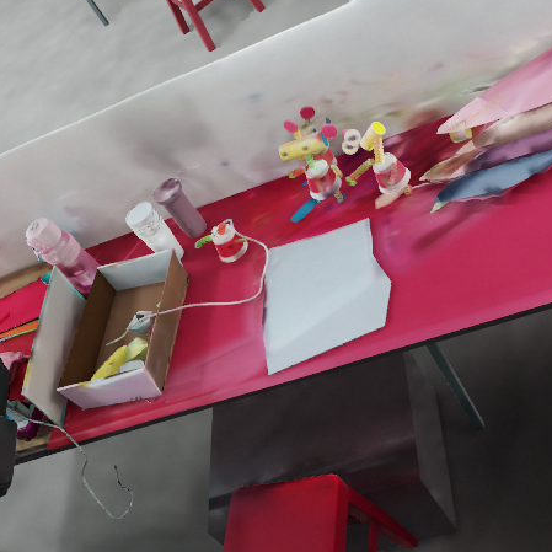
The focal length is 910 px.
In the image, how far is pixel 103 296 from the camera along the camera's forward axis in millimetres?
2337

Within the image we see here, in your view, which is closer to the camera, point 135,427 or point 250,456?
point 135,427

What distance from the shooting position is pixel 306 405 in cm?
243.8

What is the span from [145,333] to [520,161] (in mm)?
960

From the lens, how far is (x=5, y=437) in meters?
2.013

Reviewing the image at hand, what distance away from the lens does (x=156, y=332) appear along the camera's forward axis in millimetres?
2094

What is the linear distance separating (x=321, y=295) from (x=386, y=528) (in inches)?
25.20

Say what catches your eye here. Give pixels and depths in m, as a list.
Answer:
- white sheet (305,301): 2.044 m
- red stool (284,537): 2.044 m

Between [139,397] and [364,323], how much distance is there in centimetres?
55.1

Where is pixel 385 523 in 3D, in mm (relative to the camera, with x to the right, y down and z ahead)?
(270, 609, 2234)

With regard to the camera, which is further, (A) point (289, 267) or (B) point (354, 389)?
(B) point (354, 389)

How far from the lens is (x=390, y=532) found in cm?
227.0

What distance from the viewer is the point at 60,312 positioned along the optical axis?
2291mm

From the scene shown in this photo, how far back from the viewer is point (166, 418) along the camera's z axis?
206.7 cm

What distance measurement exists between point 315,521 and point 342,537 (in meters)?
0.069

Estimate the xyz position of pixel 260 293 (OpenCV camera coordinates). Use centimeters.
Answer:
(-3.7, 4.0, 213.8)

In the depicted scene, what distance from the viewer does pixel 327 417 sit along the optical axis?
2378mm

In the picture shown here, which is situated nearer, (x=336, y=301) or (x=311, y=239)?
(x=336, y=301)
